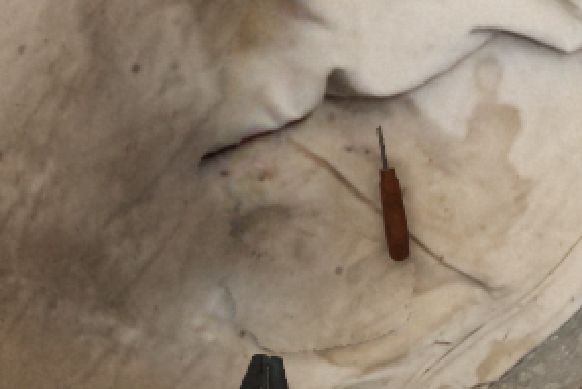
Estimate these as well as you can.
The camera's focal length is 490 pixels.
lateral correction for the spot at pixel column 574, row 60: right
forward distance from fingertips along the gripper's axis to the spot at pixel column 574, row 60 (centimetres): 19
